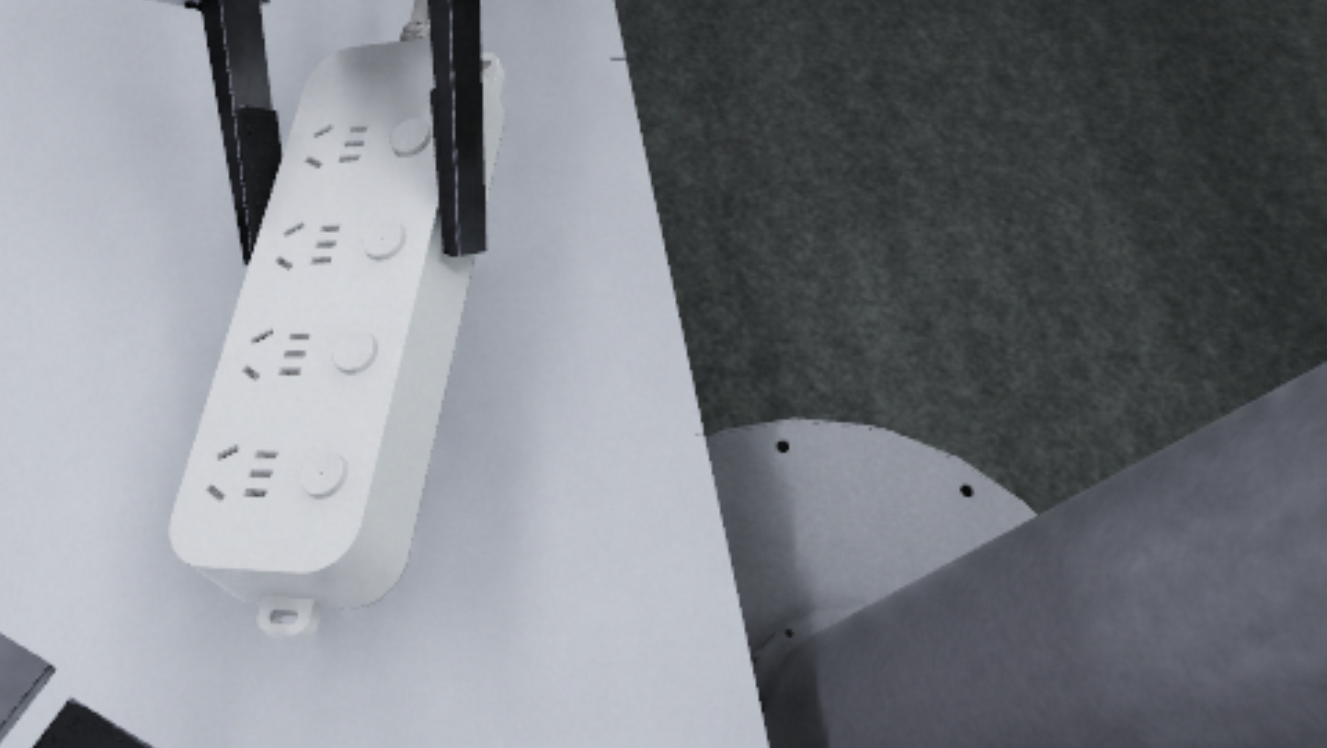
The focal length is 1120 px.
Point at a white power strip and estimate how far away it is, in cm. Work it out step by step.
Location: (384, 291)
Edges: (240, 296), (452, 362)
Span in the image = √((452 − 240)² + (362 − 296)²) = 222 px
True span ≈ 7.5 cm
Distance = focal length × true span ÷ span in the image = 1120 × 7.5 ÷ 222 = 37.8 cm
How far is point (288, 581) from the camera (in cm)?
33.1
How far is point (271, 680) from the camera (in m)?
0.409
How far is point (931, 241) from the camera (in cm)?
136.7
